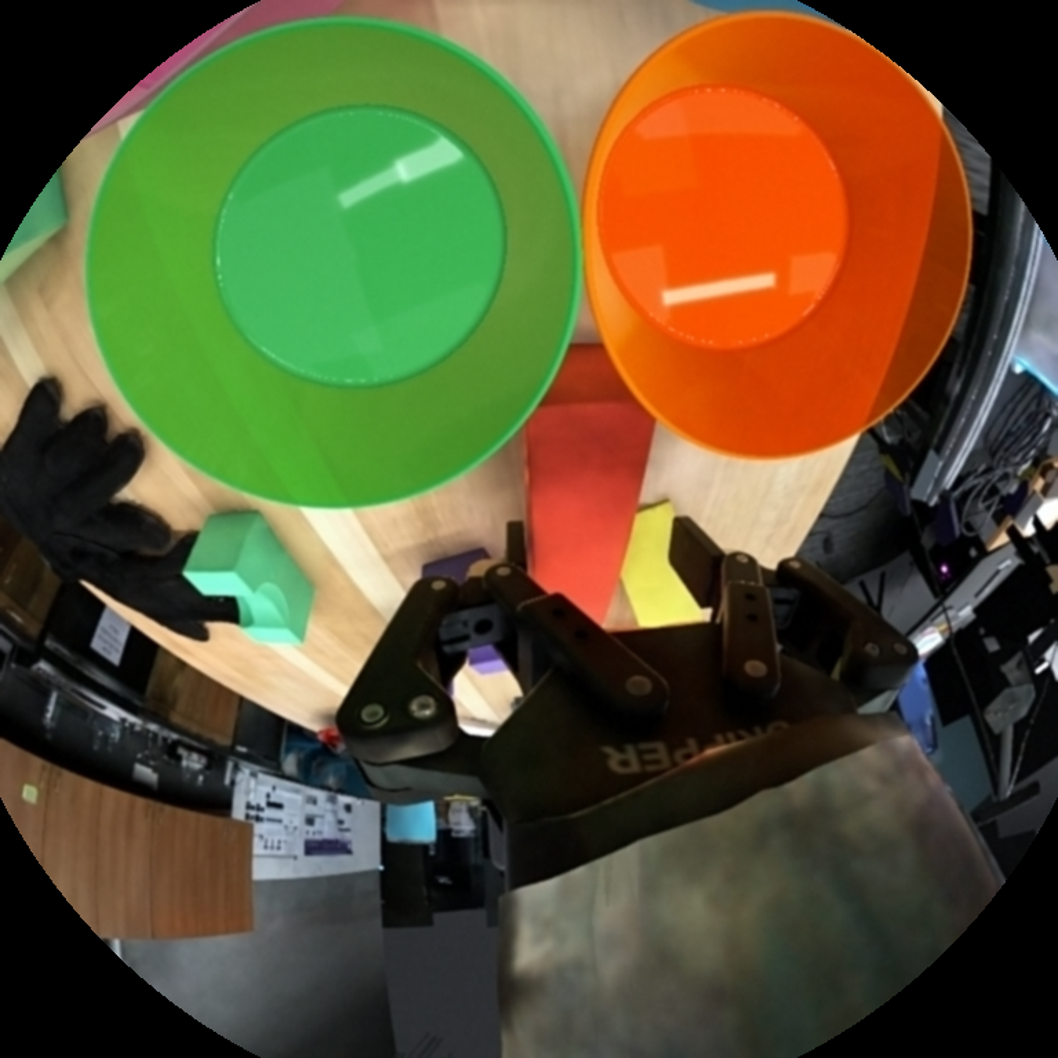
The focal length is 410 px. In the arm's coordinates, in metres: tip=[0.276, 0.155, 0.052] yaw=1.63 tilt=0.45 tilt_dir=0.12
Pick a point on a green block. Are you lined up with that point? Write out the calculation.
Green block: at (266, 586)
Where the gripper would land: (588, 494)
Gap right in the picture ≈ -0.166 m
Gap up in the picture ≈ -0.026 m
Picture right, in the arm's axes = (cos(yaw), sin(yaw)) = (cos(1.63), sin(1.63)) = (-0.059, 0.998)
Picture up, in the arm's axes = (-sin(yaw), cos(yaw)) = (-0.998, -0.059)
Move = gap right × picture right + gap up × picture up = -0.166 × (-0.059, 0.998) + (-0.026) × (-0.998, -0.059) = (0.036, -0.164) m
Target = tip + move = (0.276, 0.155) + (0.036, -0.164) = (0.312, -0.009) m
Length of the move = √(0.036² + (-0.164)²) = 0.168 m
Lined up (within 0.02 m)? 0.168 ≥ 0.02, so no
